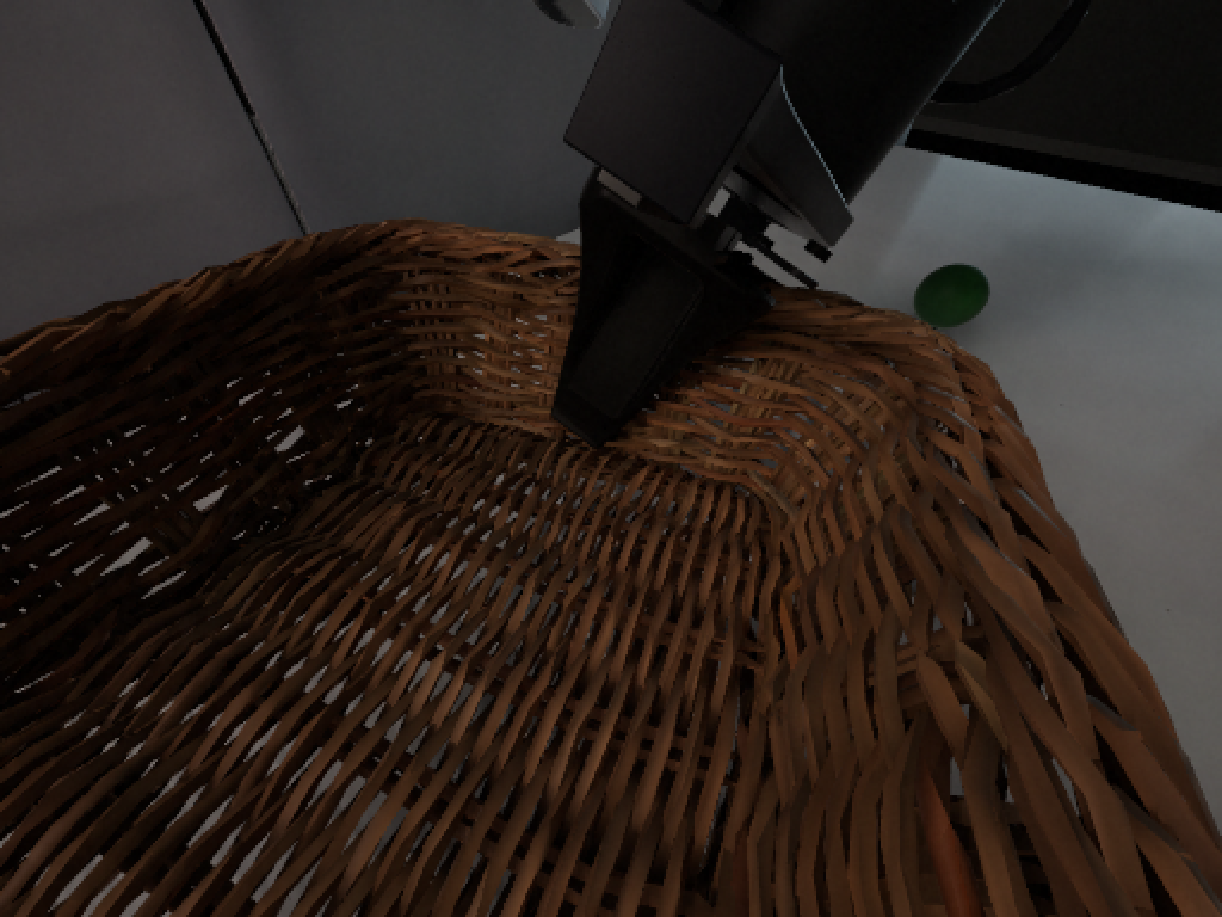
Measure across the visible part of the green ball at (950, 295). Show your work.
Physical span ≈ 4.3 cm
Edges: (929, 274), (973, 318)
Span in the image = √((973 - 929)² + (318 - 274)²) = 62 px
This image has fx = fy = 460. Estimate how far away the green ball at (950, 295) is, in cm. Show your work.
Distance from the camera = focal length × physical span / span in the image = 460 × 4.3 / 62 = 31.9 cm
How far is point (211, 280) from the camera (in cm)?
12.1
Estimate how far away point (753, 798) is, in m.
0.083
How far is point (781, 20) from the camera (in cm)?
8.9
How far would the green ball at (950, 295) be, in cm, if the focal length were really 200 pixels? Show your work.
Distance from the camera = focal length × physical span / span in the image = 200 × 4.3 / 62 = 13.9 cm
